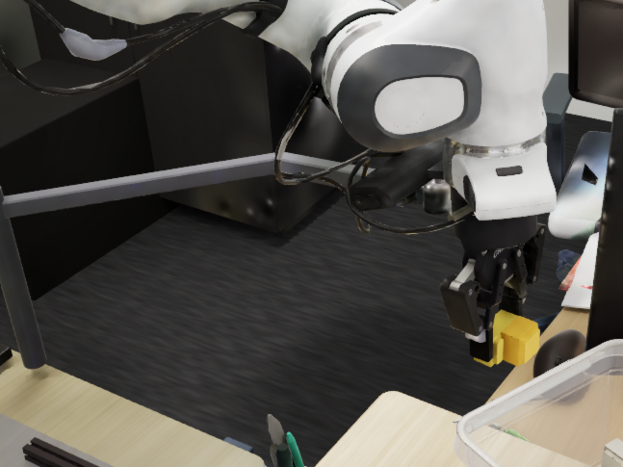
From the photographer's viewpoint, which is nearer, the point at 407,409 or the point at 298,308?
the point at 407,409

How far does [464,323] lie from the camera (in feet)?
2.82

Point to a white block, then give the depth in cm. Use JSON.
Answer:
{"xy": [613, 461], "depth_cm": 102.1}

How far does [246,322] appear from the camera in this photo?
277.8 cm

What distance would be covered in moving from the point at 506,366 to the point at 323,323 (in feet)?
1.74

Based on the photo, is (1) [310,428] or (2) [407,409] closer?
(2) [407,409]

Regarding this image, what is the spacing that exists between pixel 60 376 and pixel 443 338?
1.49 meters

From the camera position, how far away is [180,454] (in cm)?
120.8

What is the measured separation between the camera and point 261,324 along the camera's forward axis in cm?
276.6

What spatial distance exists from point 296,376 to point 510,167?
1.84 m

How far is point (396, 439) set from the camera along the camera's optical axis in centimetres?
110.9

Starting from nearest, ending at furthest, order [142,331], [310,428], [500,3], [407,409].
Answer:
[500,3], [407,409], [310,428], [142,331]

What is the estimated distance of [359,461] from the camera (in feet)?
3.55

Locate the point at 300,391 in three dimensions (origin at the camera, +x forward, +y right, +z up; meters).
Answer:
(2.504, -0.027, -0.407)

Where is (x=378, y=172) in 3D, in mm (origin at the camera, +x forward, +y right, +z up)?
(855, 59, 53)

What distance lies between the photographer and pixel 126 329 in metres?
2.78

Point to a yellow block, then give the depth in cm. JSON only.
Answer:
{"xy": [514, 340], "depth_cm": 90.0}

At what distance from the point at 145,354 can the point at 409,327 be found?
28.90 inches

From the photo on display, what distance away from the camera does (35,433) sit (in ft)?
3.99
